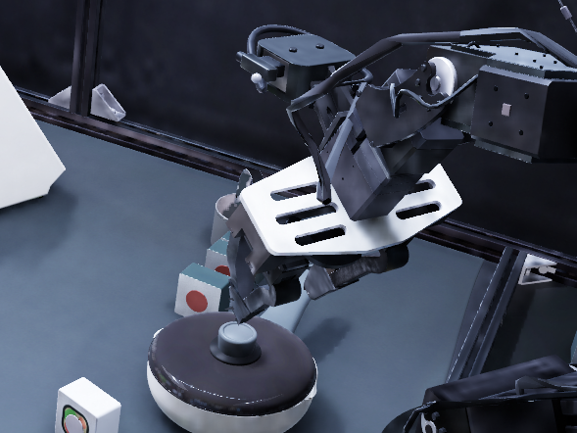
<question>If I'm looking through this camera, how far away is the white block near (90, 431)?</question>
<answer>756 mm</answer>
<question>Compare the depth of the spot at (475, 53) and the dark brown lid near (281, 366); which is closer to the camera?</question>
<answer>the spot at (475, 53)</answer>
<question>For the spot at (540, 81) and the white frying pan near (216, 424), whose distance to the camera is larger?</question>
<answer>the white frying pan near (216, 424)</answer>
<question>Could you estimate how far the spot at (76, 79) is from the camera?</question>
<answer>1141 mm</answer>
